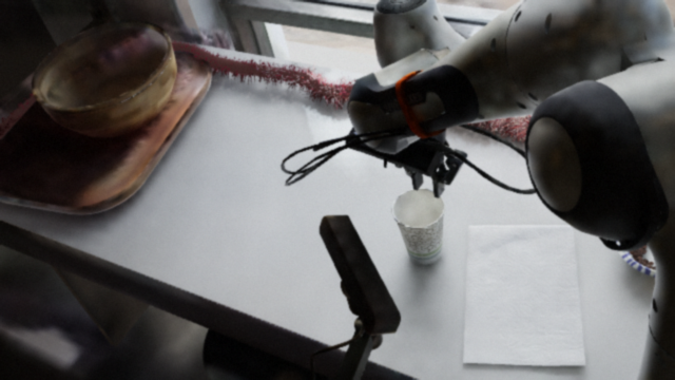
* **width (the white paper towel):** 17.8 cm
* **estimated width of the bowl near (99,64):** 30.3 cm
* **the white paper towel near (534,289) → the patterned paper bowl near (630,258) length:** 15.6 cm
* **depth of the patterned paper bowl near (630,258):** 115.2 cm
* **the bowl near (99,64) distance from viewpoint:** 181.0 cm
